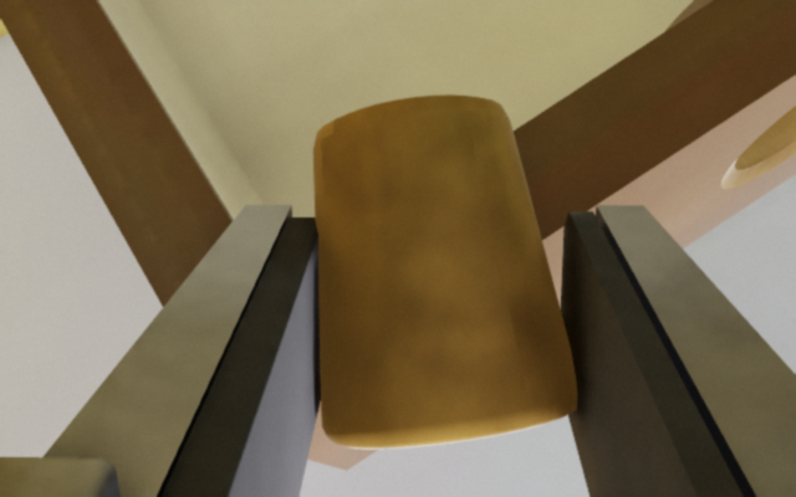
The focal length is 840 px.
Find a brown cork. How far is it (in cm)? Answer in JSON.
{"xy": [409, 260], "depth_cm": 6.3}
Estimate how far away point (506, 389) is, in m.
0.061
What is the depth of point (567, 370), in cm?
6.6
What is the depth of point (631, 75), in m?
0.130
